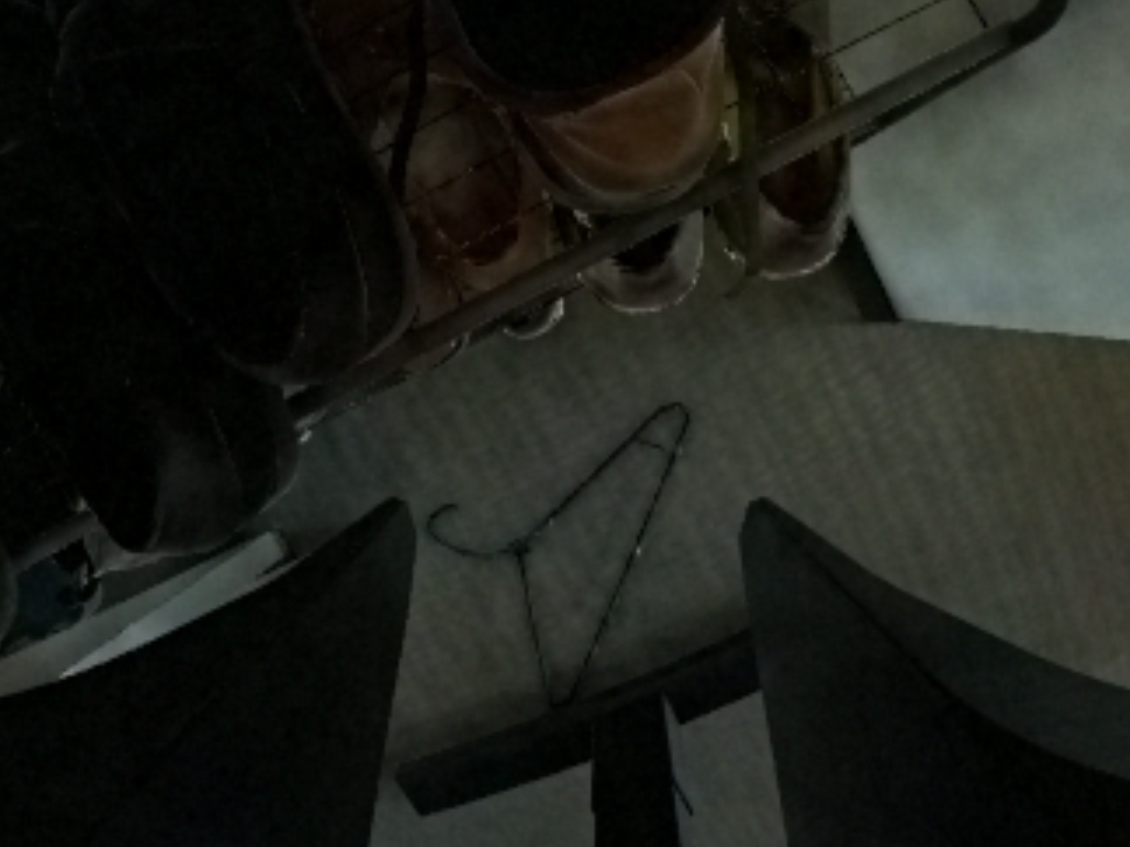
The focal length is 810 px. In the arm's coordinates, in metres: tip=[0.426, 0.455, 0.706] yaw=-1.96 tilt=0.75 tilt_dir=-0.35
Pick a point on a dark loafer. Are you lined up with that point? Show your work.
Dark loafer: pixel (274, 155)
Going straight down, the gripper lands at: (600, 328)
Gap right in the image ≈ -0.110 m
Gap up in the image ≈ 0.084 m
Image right, in the arm's axes = (cos(yaw), sin(yaw)) = (cos(-1.96), sin(-1.96)) = (-0.379, -0.925)
Image up, in the arm's axes = (-sin(yaw), cos(yaw)) = (0.925, -0.379)
Move = gap right × image right + gap up × image up = -0.110 × (-0.379, -0.925) + 0.084 × (0.925, -0.379) = (0.119, 0.070) m
Target = tip + move = (0.426, 0.455) + (0.119, 0.070) = (0.545, 0.525) m
Distance to move = √(0.119² + 0.070²) = 0.138 m
Lined up (within 0.02 m)? 0.138 ≥ 0.02, so no
